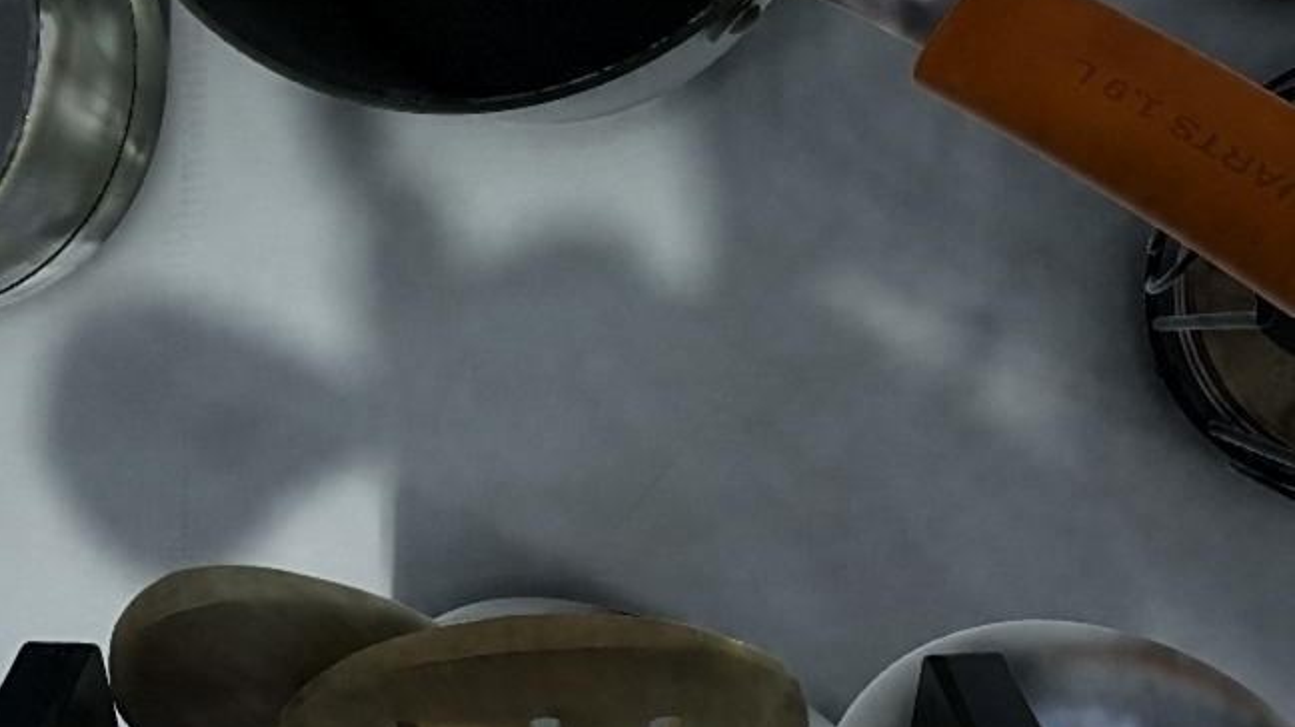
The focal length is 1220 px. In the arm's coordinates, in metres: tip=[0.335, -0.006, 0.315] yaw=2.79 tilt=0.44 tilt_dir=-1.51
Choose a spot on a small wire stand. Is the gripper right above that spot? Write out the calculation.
Small wire stand: at (1236, 464)
Where the gripper would land: (665, 417)
Offset right in the picture ≈ 0.149 m
Offset up in the picture ≈ -0.007 m
Picture right, in the arm's axes = (cos(yaw), sin(yaw)) = (cos(2.79), sin(2.79)) = (-0.939, 0.344)
Picture up, in the arm's axes = (-sin(yaw), cos(yaw)) = (-0.344, -0.939)
Move = offset right × picture right + offset up × picture up = 0.149 × (-0.939, 0.344) + (-0.007) × (-0.344, -0.939) = (-0.138, 0.058) m
New position = tip + move = (0.335, -0.006) + (-0.138, 0.058) = (0.197, 0.052) m
Length of the move = √((-0.138)² + 0.058²) = 0.150 m
Lined up (within 0.02 m)? 0.150 ≥ 0.02, so no
